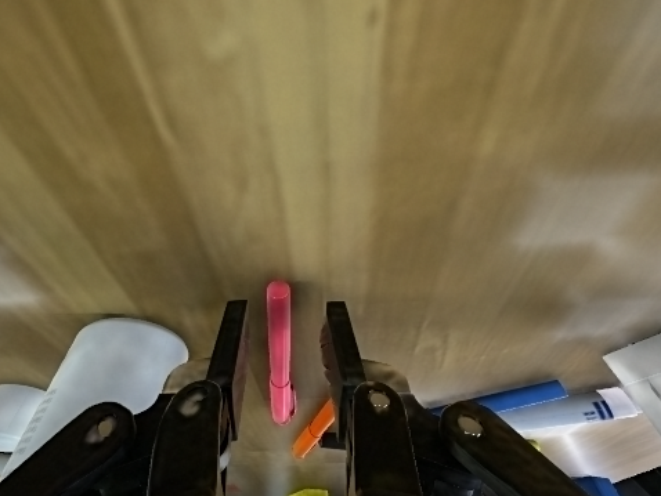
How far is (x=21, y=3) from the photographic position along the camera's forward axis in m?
0.049

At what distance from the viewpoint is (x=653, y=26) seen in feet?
0.230

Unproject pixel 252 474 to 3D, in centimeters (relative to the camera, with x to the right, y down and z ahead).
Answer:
(-8.9, 24.0, 35.5)

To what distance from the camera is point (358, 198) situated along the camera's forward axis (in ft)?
0.309

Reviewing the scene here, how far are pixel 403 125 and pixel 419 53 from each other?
0.016m

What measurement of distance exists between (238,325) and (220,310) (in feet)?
0.113

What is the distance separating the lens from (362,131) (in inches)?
3.10

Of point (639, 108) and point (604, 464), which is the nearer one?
point (639, 108)

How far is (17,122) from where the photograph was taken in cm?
6.4

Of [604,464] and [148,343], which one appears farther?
[604,464]

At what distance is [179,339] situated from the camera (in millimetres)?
138

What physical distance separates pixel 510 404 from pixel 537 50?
195mm

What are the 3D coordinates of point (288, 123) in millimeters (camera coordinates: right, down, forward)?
(-11, -32, 74)

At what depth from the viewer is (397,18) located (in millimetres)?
61

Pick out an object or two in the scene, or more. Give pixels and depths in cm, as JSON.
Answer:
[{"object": "pink marker", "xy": [281, 306], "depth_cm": 11.5}, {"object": "blue marker", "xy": [557, 390], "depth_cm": 19.8}]

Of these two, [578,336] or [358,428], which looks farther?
[578,336]

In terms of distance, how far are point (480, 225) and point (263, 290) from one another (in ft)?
0.261

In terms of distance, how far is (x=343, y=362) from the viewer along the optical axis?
0.091m
